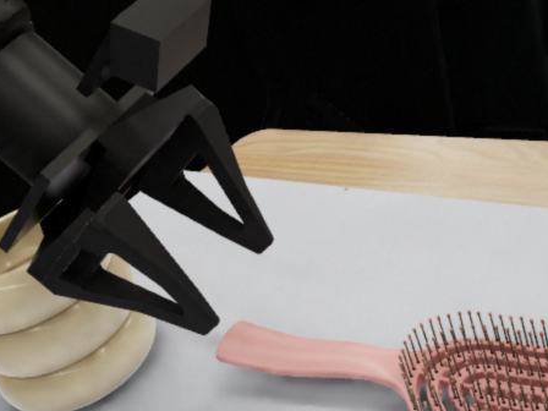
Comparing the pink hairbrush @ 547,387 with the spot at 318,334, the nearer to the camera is the pink hairbrush @ 547,387.
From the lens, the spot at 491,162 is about sixty-one centimetres away.
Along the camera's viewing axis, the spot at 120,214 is thirty-six centimetres out.
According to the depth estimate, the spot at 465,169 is sixty-two centimetres from the camera.
